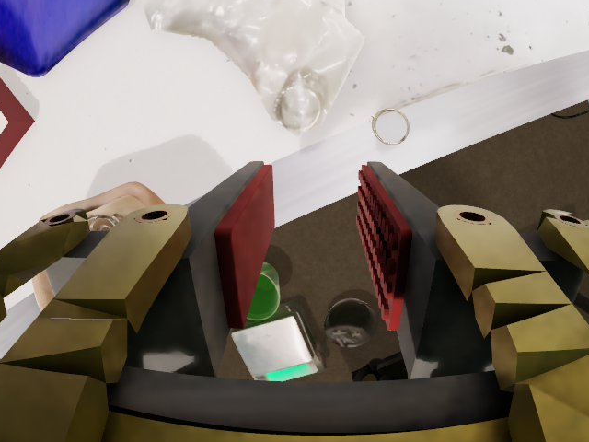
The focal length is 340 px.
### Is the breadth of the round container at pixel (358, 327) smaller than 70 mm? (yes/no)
no

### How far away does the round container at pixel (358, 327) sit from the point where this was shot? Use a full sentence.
Measured from the camera, the round container at pixel (358, 327) is 0.614 m away.

